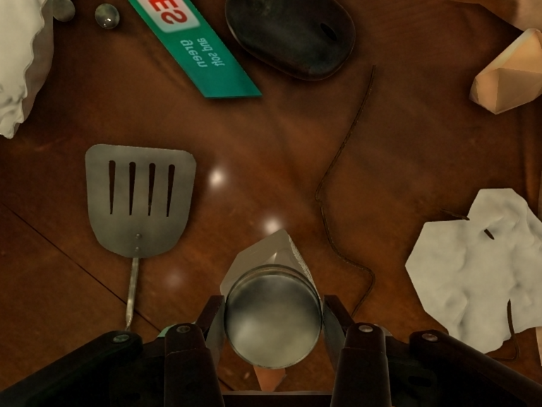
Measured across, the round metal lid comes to 4.2 centimeters.
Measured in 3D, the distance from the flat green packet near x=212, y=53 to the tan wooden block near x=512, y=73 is 20.3 centimeters.
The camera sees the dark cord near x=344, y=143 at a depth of 24.6 centimeters.
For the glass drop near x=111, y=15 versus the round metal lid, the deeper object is the glass drop.
